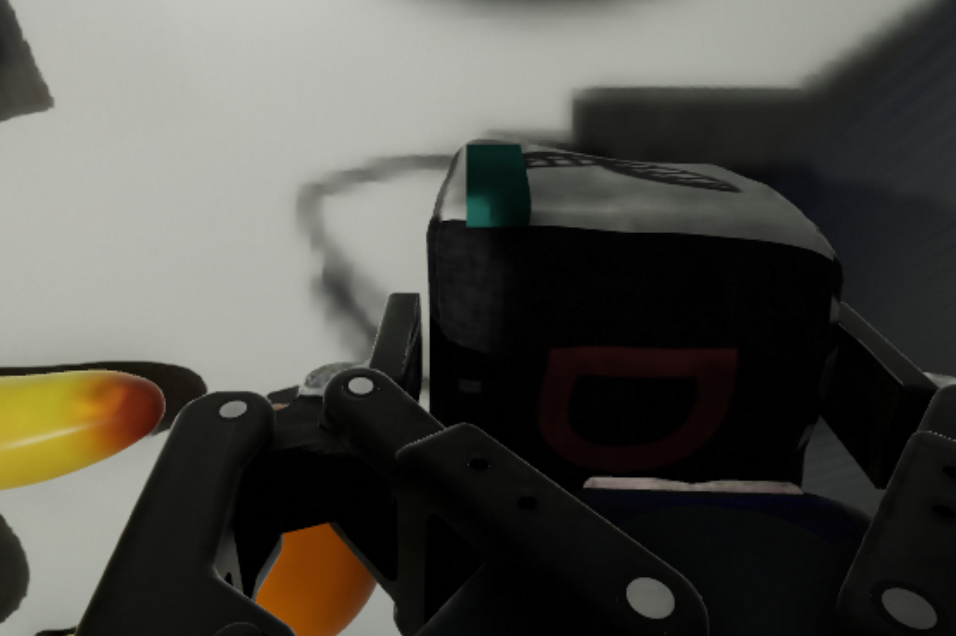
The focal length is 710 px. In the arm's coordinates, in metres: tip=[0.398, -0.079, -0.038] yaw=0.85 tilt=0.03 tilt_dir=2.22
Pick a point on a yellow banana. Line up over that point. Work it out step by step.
Yellow banana: at (57, 424)
Where the gripper would land: (571, 240)
Gap right in the picture ≈ -0.148 m
Gap up in the picture ≈ -0.048 m
Picture right, in the arm's axes = (cos(yaw), sin(yaw)) = (cos(0.85), sin(0.85)) = (0.660, 0.751)
Picture up, in the arm's axes = (-sin(yaw), cos(yaw)) = (-0.751, 0.660)
Move = gap right * picture right + gap up * picture up = -0.148 * (0.660, 0.751) + (-0.048) * (-0.751, 0.660) = (-0.062, -0.143) m
New position = tip + move = (0.398, -0.079) + (-0.062, -0.143) = (0.336, -0.222) m
Length of the move = sqrt((-0.062)^2 + (-0.143)^2) = 0.156 m
Already lined up (within 0.02 m)? 0.156 >= 0.02, so no
